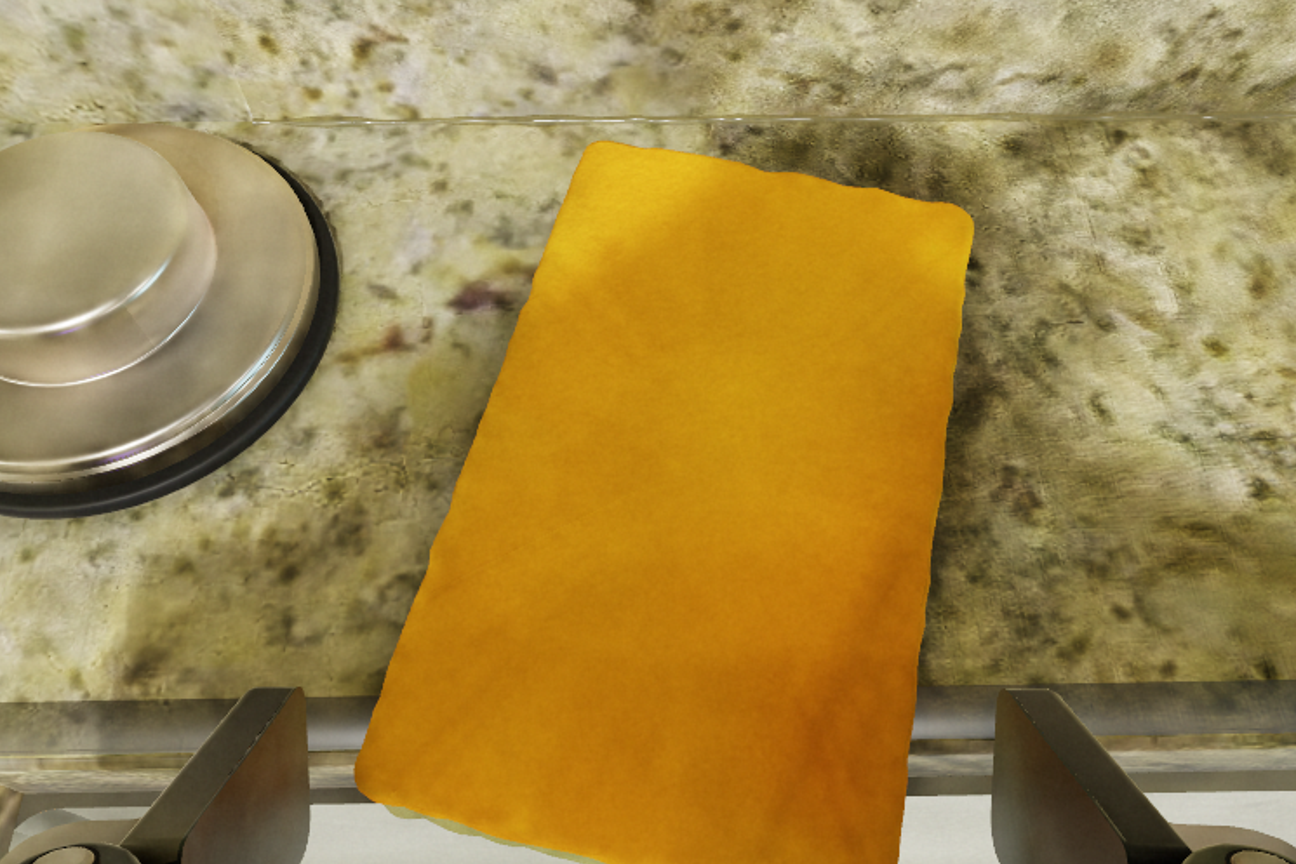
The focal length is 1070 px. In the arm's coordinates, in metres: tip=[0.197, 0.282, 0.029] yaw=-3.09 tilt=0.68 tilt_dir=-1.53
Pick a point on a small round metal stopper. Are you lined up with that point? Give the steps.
Small round metal stopper: pixel (16, 369)
Spot straight below the gripper: (649, 728)
Offset right in the picture ≈ -0.099 m
Offset up in the picture ≈ 0.051 m
Picture right, in the arm's axes = (cos(yaw), sin(yaw)) = (cos(-3.09), sin(-3.09)) = (-0.999, -0.052)
Picture up, in the arm's axes = (-sin(yaw), cos(yaw)) = (0.052, -0.999)
Move = offset right × picture right + offset up × picture up = -0.099 × (-0.999, -0.052) + 0.051 × (0.052, -0.999) = (0.102, -0.046) m
Target = tip + move = (0.197, 0.282) + (0.102, -0.046) = (0.299, 0.236) m
Distance to move = √(0.102² + (-0.046)²) = 0.112 m
Lined up (within 0.02 m)? 0.112 ≥ 0.02, so no
